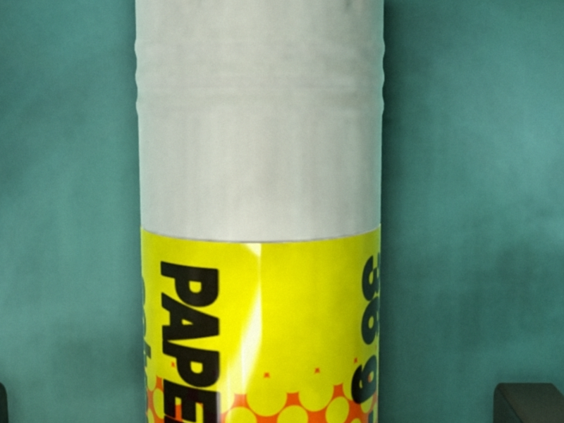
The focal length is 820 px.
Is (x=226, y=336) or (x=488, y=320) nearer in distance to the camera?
(x=226, y=336)

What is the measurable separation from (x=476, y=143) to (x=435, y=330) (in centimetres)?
2.9

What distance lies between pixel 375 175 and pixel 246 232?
0.018 meters

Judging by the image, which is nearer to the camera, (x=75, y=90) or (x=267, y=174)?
(x=267, y=174)

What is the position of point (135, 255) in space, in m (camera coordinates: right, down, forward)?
(-0.022, 0.007, 0.124)

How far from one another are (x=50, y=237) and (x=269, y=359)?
0.164 ft

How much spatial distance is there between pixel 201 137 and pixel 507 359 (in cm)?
6.5

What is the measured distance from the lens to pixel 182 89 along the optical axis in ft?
0.285

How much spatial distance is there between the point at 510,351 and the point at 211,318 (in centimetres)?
5.7

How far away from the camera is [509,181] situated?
0.121 metres

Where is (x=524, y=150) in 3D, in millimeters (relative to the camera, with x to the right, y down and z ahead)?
(35, -9, 119)

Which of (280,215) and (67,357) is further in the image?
(67,357)

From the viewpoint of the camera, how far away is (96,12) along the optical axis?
11.2 cm

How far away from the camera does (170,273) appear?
3.58 inches

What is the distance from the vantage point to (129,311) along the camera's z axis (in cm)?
12.5

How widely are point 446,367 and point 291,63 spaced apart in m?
0.062

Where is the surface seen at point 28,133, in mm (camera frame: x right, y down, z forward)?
(-37, -11, 119)

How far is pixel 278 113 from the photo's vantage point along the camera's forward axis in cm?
8.5

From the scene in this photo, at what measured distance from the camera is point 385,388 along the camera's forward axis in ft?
0.414

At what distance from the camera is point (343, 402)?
93 mm

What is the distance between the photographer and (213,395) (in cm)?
9.0
